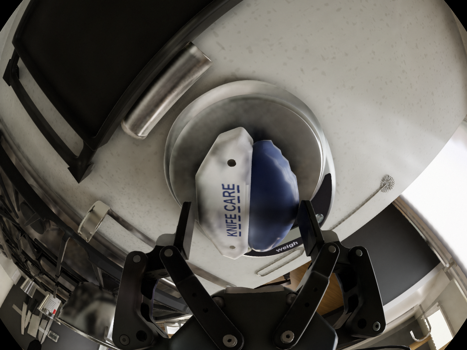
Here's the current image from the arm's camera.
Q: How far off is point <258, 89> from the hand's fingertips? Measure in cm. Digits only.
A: 8.4
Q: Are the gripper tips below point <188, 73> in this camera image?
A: yes
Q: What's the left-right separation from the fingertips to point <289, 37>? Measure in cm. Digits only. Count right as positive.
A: 3.7
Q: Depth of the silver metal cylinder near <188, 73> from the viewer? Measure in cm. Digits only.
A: 12.1
